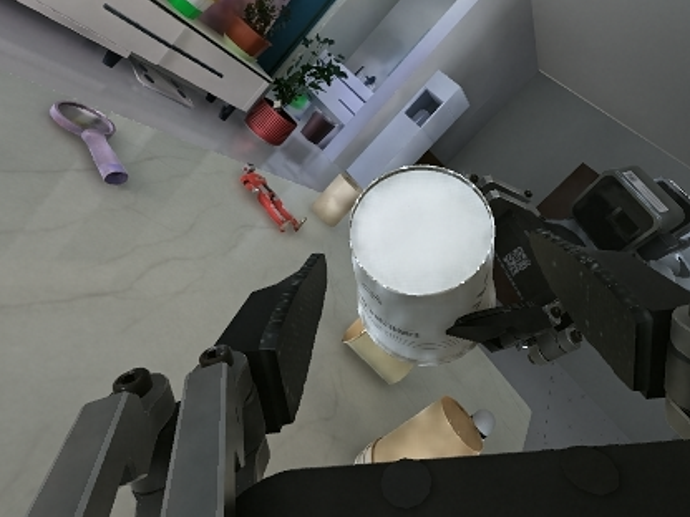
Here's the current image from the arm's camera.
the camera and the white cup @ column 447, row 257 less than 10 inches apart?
yes
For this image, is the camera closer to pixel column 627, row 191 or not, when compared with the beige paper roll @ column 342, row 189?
yes
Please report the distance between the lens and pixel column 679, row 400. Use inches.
2.6 inches
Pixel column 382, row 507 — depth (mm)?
45 millimetres
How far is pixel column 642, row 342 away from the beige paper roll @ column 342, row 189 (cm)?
74.4 centimetres
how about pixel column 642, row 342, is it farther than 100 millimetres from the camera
no
